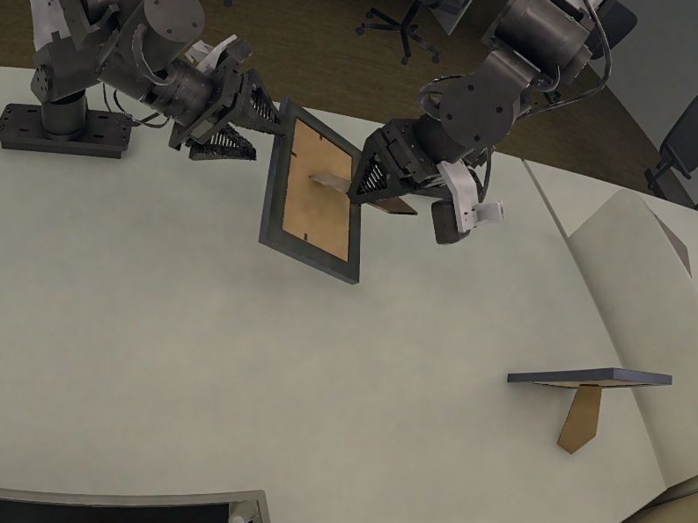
From where the picture was taken, the spot at pixel (21, 199) is about 0.47 metres away.
Relative to the camera, the spot at pixel (312, 271) sits at a depth of 0.61 metres.
The camera's distance to the spot at pixel (504, 424) comes out to 0.58 metres.
From the viewpoint of this photo, the spot at pixel (327, 499) is 0.44 metres away.
The white desk divider near (622, 257) has a depth from the camera of 0.77 metres.
